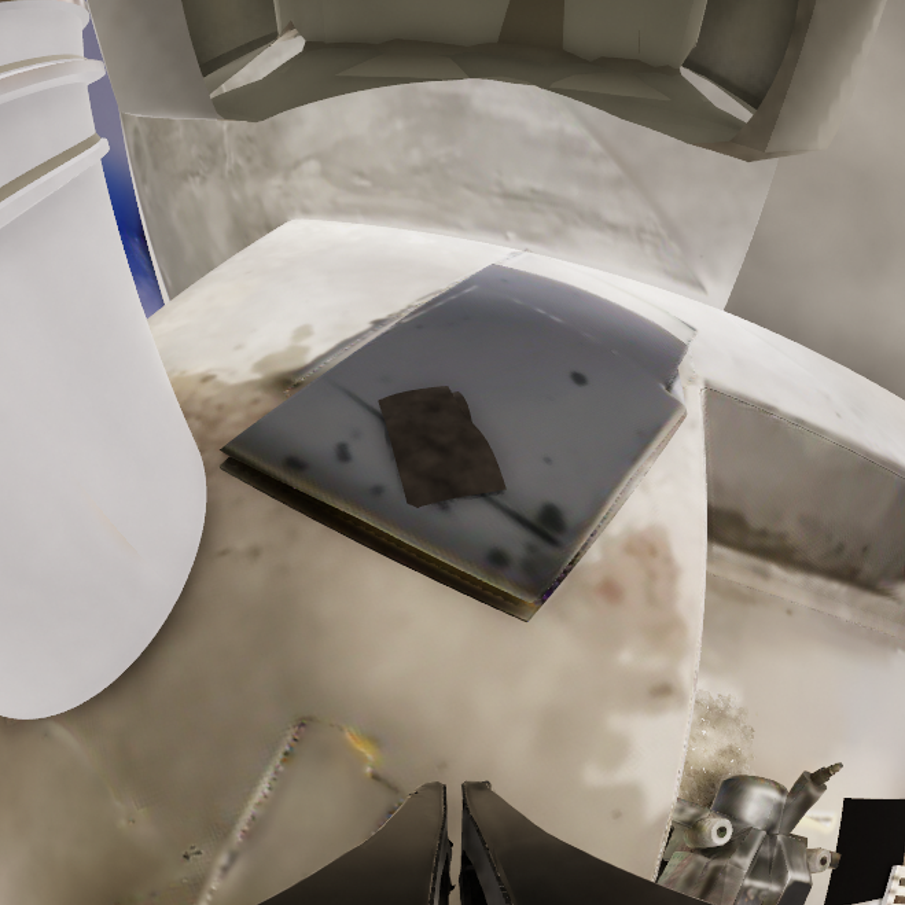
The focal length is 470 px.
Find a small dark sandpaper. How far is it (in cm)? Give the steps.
Position in the image: (438, 445)
Edge pixels: (395, 457), (481, 433)
Size in the image = √((481 - 395)² + (457 - 433)²) = 89 px
Real size ≈ 3.5 cm
Distance from the camera = focal length · real size / size in the image = 470 · 3.5 / 89 = 18.5 cm
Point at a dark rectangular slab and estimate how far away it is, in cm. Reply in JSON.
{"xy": [525, 371], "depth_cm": 22.4}
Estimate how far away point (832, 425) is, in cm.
22.5
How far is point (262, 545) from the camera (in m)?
0.161
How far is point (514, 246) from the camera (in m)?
0.330
